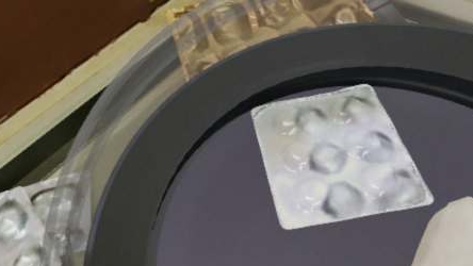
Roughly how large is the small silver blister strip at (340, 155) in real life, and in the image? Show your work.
True span ≈ 5.8 cm
Edge pixels: (266, 170), (402, 143)
Apparent span = √((402 - 266)² + (170 - 143)²) = 139 px
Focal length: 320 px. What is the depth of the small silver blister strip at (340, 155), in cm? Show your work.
Depth = focal length × true span / apparent span = 320 × 5.8 / 139 = 13.4 cm
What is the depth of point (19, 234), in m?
0.140
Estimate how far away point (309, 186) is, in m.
0.129
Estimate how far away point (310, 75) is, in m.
0.163
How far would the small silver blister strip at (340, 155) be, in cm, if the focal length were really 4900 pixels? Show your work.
Depth = focal length × true span / apparent span = 4900 × 5.8 / 139 = 204.5 cm
